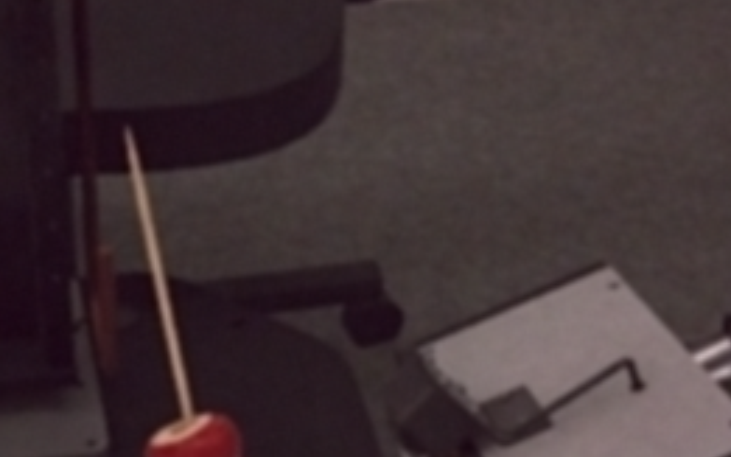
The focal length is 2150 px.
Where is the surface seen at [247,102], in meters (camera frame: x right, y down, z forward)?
(-0.082, -0.088, 1.510)

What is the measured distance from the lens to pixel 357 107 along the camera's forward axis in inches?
93.41

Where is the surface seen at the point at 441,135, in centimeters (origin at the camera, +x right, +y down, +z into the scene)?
(8.2, -10.0, 233.4)

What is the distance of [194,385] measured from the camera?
4.840 feet

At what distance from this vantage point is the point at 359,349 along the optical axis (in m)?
2.033

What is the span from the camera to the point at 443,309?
2086 mm

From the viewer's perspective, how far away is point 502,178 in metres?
2.273

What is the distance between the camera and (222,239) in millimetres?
2166

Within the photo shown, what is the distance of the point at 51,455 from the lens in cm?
139.1

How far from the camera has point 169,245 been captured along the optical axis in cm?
215.6

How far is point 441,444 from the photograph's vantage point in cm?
67.7
